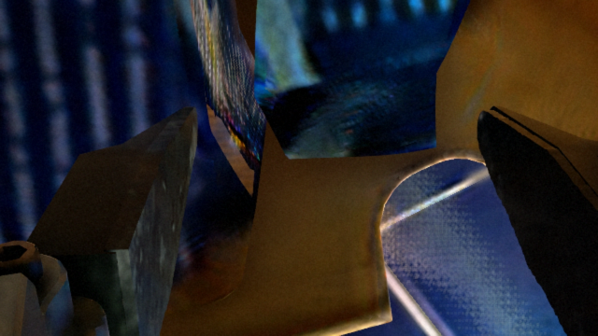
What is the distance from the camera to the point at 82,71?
0.148 metres

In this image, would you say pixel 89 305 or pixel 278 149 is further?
pixel 278 149

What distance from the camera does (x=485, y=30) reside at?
21.0 cm

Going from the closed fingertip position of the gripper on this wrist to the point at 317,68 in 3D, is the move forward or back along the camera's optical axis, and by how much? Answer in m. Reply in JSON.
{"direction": "forward", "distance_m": 0.022}

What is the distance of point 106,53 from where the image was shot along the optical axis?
14.7 centimetres

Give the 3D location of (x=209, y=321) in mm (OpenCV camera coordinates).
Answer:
(-24, 41, 183)

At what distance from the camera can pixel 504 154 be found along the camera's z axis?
0.389ft

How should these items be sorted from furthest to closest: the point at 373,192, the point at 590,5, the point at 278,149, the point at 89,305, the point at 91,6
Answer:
1. the point at 278,149
2. the point at 373,192
3. the point at 590,5
4. the point at 91,6
5. the point at 89,305

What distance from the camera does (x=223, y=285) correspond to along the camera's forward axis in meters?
0.185

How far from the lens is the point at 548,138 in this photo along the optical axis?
0.104 meters

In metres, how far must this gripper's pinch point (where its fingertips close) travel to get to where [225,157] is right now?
0.042

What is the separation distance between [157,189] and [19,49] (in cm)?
7.3

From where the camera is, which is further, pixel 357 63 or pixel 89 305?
pixel 357 63

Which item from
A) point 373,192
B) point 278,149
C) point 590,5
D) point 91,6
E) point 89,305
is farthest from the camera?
point 278,149

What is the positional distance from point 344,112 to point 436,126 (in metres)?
0.037

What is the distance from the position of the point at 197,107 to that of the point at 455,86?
8.5 cm

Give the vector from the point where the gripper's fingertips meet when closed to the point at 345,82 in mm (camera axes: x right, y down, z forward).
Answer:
(3, -11, 27)

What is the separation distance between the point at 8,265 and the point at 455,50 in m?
0.174

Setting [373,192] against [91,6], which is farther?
[373,192]

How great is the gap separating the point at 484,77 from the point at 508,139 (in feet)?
0.291

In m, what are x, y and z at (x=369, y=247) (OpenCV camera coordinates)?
(0.019, 0.021, 0.182)

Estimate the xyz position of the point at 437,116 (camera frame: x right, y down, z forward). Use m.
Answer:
(0.041, -0.015, 0.201)

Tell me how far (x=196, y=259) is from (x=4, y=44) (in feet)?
0.234

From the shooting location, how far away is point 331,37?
152mm

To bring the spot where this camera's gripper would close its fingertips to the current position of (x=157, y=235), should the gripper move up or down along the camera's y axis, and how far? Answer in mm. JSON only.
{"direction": "down", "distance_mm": 19}

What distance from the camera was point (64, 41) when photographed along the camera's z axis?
0.479 feet

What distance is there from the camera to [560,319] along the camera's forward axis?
9.5 cm
